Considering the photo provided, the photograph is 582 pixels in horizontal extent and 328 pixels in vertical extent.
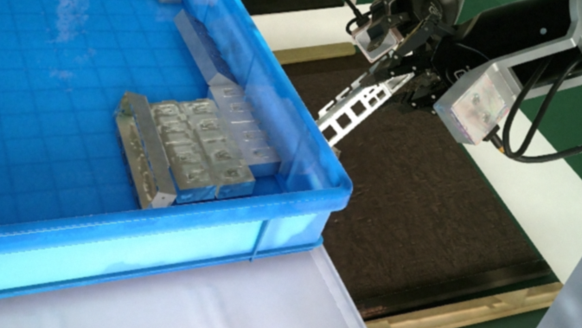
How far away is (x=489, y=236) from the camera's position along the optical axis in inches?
40.23

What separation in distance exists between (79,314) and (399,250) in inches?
21.87

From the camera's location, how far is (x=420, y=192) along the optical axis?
106.8 centimetres

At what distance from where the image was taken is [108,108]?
0.675 m

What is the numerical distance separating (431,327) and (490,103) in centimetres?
36.9

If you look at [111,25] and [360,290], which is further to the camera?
[360,290]

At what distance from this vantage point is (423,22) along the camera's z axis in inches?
27.43

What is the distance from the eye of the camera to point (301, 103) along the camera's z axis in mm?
632

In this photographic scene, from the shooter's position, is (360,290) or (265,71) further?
(360,290)

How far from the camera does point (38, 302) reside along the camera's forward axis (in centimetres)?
51.2

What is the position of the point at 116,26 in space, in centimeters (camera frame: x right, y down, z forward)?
(-18.5, -14.6, 77.7)

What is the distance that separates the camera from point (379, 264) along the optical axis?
963 mm

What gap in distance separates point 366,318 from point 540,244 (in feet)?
1.063

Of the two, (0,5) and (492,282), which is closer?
(0,5)

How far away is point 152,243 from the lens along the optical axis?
0.525 meters

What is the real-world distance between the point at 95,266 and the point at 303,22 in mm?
961

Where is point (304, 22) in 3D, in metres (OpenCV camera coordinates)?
(0.027, -0.272, 1.404)

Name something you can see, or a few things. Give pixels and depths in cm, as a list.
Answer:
- silver metal bracket (205, 61): 72.0 cm
